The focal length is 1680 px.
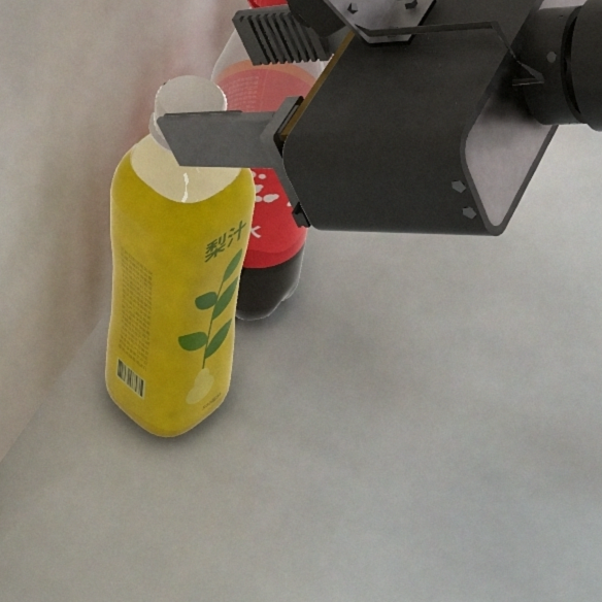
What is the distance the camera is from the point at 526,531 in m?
0.844

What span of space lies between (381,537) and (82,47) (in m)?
0.286

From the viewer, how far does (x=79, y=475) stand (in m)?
0.835

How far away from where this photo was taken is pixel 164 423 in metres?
0.838

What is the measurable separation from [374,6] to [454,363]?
1.033 feet

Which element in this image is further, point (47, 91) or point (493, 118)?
point (47, 91)

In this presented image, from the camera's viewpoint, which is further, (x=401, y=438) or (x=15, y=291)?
(x=401, y=438)

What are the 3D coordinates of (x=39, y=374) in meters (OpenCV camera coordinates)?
(-0.130, 0.037, 0.837)

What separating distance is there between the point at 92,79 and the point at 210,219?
0.269 ft

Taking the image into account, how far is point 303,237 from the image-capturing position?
2.853 ft

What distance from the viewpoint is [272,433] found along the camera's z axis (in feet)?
2.833

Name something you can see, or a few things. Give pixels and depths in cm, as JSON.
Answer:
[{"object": "yellow drink bottle", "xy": [147, 357], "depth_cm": 80.5}]

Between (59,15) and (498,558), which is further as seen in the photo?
(498,558)

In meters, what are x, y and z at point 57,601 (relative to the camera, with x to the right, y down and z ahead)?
(-0.115, 0.142, 0.791)

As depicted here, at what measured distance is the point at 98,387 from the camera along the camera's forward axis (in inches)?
34.23

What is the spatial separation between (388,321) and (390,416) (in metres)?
0.063

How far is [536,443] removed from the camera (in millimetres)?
878

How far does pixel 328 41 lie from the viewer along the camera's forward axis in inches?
27.35
